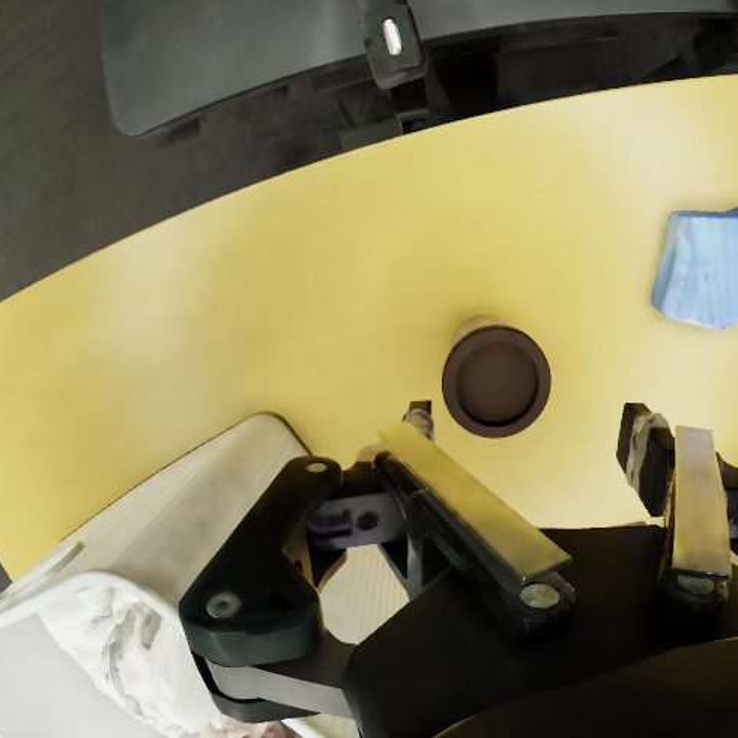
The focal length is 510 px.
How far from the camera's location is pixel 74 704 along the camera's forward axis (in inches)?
11.38

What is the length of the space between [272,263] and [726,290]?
0.24m

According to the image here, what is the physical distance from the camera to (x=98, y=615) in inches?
10.21

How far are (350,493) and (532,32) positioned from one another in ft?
2.98

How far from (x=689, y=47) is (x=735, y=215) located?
19.0cm

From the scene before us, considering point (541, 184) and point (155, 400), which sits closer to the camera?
point (541, 184)

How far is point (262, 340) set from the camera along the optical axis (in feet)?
0.89

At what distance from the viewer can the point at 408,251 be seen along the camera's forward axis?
24.7 cm

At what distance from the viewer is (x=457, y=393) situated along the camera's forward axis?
8.29 inches

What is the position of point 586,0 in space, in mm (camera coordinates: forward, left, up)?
(210, -116, 203)

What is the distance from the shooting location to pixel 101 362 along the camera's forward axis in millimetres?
293

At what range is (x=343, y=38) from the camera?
237 millimetres

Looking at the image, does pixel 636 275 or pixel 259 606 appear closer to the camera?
pixel 259 606

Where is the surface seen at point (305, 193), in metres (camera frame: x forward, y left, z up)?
(0.245, 0.033, 0.088)

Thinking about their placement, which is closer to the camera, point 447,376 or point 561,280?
point 447,376

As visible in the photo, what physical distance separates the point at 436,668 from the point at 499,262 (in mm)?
211

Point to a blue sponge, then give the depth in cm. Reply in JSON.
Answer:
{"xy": [710, 283], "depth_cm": 21.6}

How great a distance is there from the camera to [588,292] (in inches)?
9.45
